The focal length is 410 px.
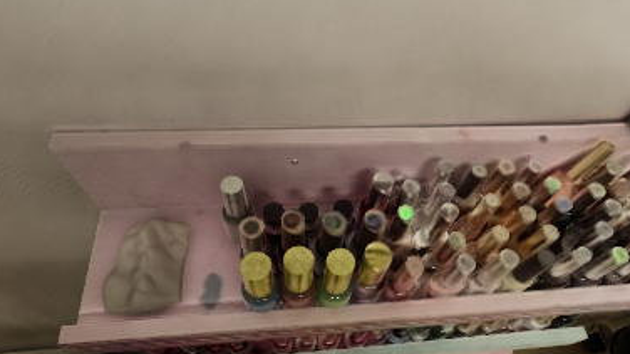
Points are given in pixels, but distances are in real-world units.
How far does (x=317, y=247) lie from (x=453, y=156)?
0.140 m

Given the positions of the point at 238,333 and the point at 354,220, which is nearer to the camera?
the point at 238,333

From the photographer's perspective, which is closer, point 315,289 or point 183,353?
point 315,289

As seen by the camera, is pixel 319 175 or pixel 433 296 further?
pixel 319 175

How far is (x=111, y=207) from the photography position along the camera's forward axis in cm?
37.3

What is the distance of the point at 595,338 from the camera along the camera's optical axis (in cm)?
93.2

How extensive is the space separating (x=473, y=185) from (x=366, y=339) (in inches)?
9.62

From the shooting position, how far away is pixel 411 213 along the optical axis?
305 millimetres

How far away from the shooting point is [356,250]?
12.58 inches

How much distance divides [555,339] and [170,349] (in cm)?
47.8

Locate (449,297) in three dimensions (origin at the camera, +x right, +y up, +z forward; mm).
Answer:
(110, -99, 320)

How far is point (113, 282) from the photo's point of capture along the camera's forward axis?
1.081 feet

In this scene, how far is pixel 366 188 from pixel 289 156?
88 mm

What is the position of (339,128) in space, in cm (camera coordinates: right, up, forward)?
(2.0, 3.8, 32.5)

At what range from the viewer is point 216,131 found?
12.46 inches

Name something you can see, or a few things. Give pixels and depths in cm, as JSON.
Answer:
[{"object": "reddish-brown polish bottle", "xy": [309, 294], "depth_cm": 29.7}]

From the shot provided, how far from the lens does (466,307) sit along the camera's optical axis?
31.6cm

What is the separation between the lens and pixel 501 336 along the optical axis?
49.7cm
